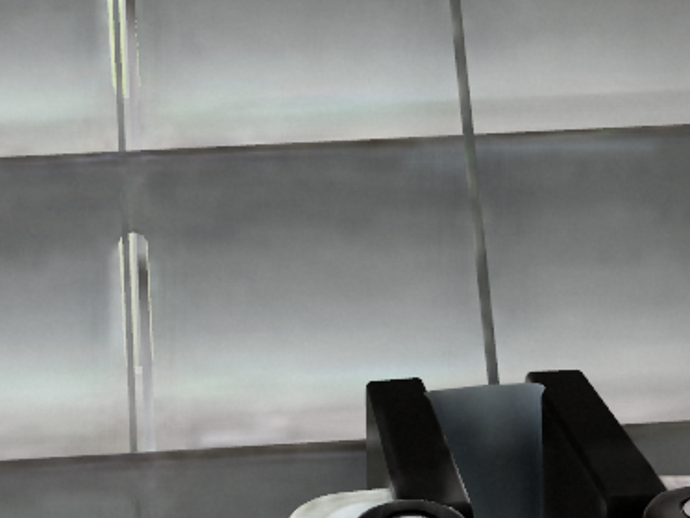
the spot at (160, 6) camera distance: 0.196 m
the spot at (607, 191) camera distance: 0.194 m
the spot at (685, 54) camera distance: 0.210 m
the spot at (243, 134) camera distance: 0.204 m
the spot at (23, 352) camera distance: 0.189 m
